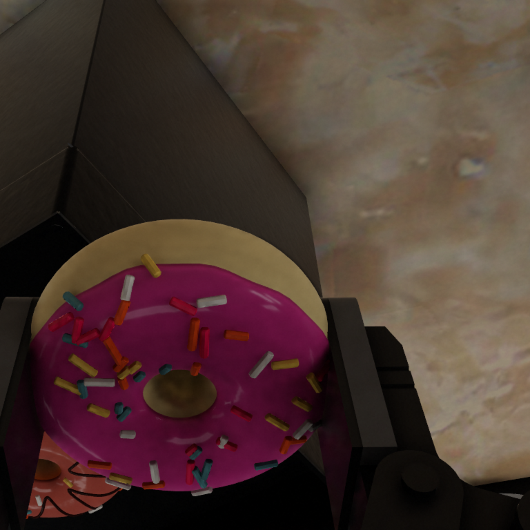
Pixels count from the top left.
Query: For a two-finger grasp, how wide is the pink mini donut @ (x=232, y=378), in m?
Result: about 0.050m
Query: Find the distance between the pink mini donut @ (x=232, y=378) and the camera. In m, please.
Result: about 0.135m
